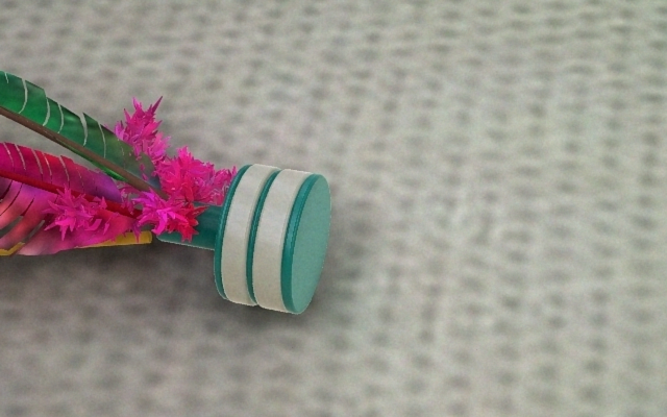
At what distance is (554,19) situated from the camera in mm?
468

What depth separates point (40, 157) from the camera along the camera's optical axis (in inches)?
15.57

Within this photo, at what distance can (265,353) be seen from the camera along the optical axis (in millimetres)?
392

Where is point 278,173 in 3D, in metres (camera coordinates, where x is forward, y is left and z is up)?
(0.386, 0.014, 0.009)

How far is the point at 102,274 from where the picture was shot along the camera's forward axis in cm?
41.4

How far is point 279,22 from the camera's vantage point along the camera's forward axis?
0.477 meters

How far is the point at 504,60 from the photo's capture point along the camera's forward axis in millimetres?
457

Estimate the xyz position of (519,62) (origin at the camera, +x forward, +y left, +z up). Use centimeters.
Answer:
(45.7, -5.8, 4.5)

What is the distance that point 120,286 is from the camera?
0.411m

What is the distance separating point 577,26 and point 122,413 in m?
0.190

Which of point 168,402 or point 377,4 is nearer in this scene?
point 168,402

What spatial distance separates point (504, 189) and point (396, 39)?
72mm

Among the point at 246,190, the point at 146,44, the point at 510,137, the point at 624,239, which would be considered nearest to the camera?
the point at 246,190

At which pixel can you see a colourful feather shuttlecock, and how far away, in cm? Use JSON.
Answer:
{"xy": [285, 265], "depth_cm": 37.2}

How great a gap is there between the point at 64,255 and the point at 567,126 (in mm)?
152

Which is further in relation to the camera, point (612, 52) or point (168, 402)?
point (612, 52)

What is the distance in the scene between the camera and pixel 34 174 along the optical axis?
393mm

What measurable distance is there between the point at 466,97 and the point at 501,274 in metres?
0.069
